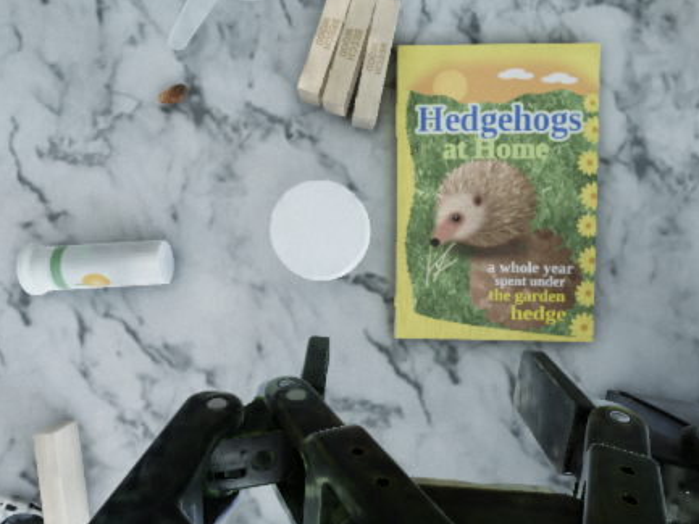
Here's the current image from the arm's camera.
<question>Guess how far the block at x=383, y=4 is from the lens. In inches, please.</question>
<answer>About 11.5 in</answer>
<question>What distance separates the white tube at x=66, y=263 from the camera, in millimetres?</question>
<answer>About 288 mm</answer>
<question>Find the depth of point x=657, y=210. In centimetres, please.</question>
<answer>About 32.0 cm</answer>
